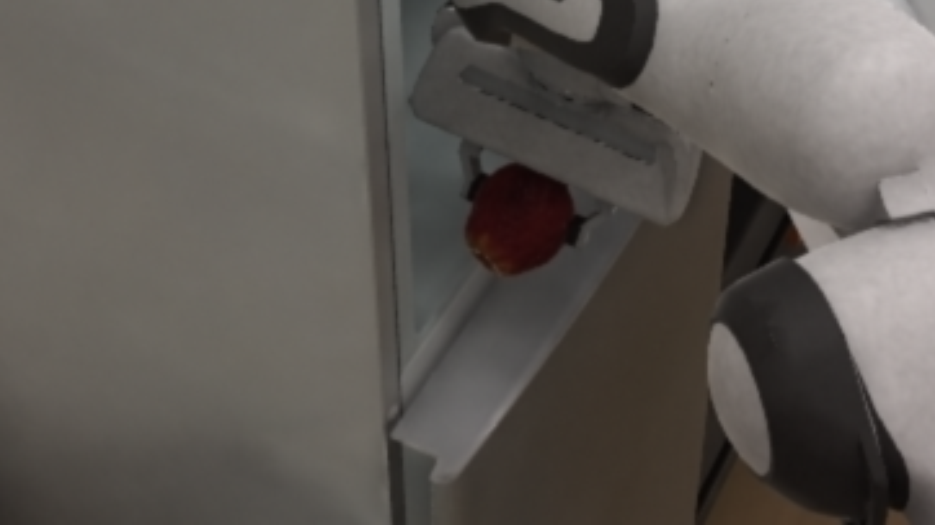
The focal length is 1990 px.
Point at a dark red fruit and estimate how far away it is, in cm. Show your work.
Position in the image: (520, 236)
Edges: (495, 273), (540, 173)
Apparent span = √((540 - 495)² + (273 - 173)²) = 110 px
Actual span ≈ 7.5 cm
Distance = focal length · actual span / apparent span = 1990 · 7.5 / 110 = 135.7 cm
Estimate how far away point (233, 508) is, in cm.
155.3
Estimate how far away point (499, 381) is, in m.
1.409
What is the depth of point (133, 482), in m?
1.613
